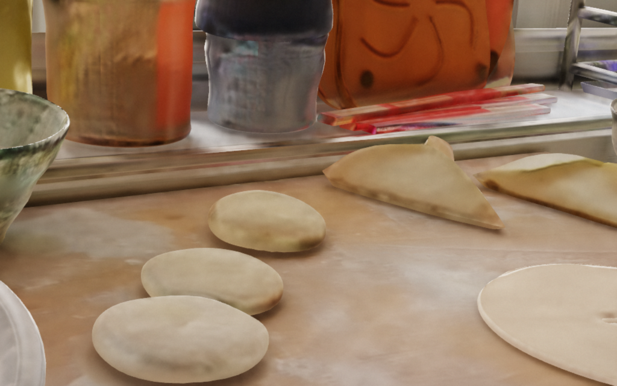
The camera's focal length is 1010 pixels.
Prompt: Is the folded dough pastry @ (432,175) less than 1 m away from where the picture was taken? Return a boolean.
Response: true

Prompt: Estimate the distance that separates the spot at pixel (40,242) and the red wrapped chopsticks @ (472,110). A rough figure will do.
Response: The red wrapped chopsticks @ (472,110) lies at a distance from the spot at pixel (40,242) of about 0.37 m.

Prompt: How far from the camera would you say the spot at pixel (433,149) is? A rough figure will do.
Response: From the viewpoint of this photo, the spot at pixel (433,149) is 0.57 m away.

